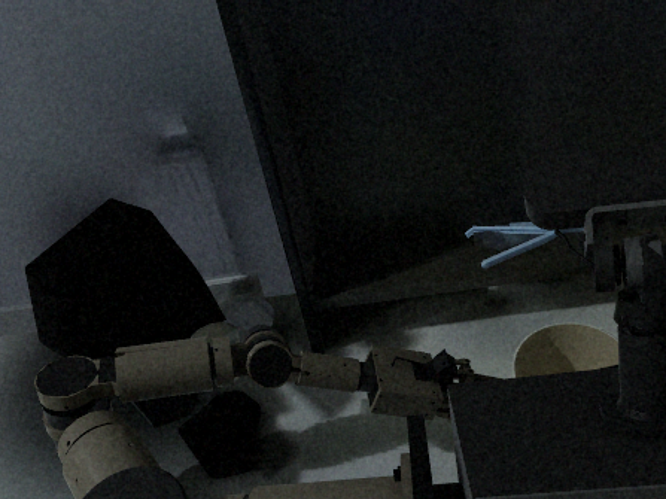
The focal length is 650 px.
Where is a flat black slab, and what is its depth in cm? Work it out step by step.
Location: (210, 441)
Opposite edges: (196, 459), (262, 412)
Apparent size = √((262 − 196)² + (459 − 412)²) = 81 px
Physical size ≈ 12.8 cm
Depth = focal length × physical size / apparent size = 650 × 12.8 / 81 = 102.7 cm
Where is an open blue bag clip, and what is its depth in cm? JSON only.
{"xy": [511, 252], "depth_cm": 102.6}
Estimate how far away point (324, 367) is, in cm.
78.7
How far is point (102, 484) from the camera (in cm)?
57.2
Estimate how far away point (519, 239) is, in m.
1.058
